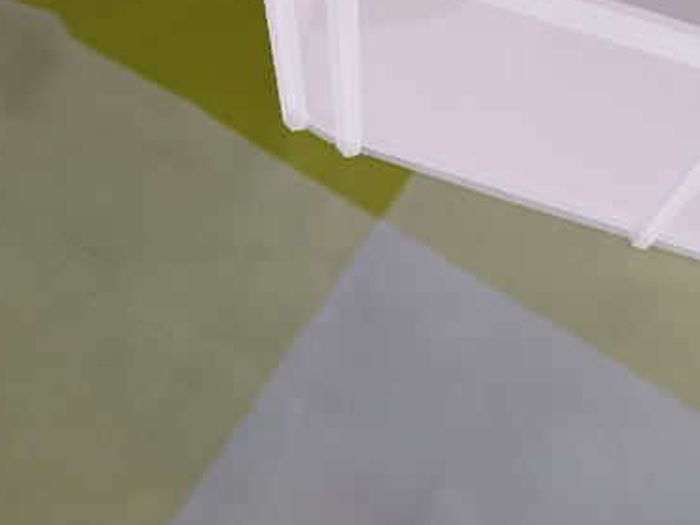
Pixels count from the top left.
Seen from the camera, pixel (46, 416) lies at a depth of 13 cm.
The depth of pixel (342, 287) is 14 cm.
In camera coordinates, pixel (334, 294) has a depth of 14 cm.
